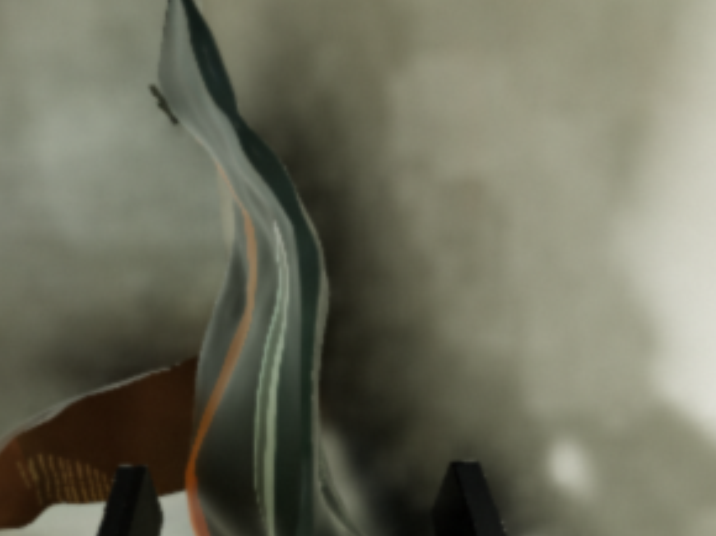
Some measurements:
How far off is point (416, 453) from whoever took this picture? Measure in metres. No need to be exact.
About 0.14 m.
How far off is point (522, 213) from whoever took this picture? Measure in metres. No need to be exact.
About 0.08 m.
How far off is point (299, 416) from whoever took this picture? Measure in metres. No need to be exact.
About 0.09 m.
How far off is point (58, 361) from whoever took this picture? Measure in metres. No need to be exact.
About 0.24 m.
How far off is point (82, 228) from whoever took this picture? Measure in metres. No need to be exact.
About 0.21 m.
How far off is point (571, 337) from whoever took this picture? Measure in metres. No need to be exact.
About 0.08 m.
